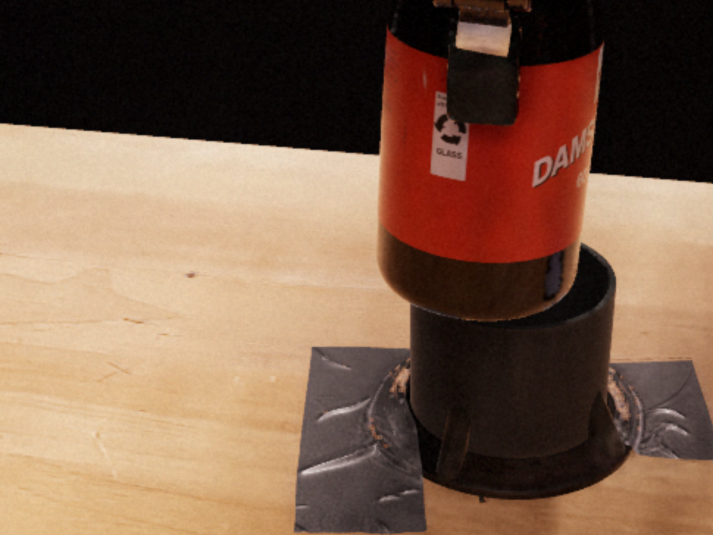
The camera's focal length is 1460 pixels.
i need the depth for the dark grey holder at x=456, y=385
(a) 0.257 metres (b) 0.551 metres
b
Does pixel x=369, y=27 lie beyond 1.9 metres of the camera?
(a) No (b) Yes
a
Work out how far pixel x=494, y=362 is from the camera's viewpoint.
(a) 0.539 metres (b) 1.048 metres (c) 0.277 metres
a
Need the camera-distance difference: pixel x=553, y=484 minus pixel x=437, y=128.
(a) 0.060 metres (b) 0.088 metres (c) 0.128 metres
b
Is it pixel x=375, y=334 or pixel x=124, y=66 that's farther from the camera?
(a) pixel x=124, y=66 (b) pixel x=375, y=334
a
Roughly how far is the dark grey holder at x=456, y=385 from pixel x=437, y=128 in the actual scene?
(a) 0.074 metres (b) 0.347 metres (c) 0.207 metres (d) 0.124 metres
d
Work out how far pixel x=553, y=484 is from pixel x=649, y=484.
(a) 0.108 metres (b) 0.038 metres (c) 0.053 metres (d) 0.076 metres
b
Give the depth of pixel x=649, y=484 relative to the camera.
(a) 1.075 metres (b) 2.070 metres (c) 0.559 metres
c
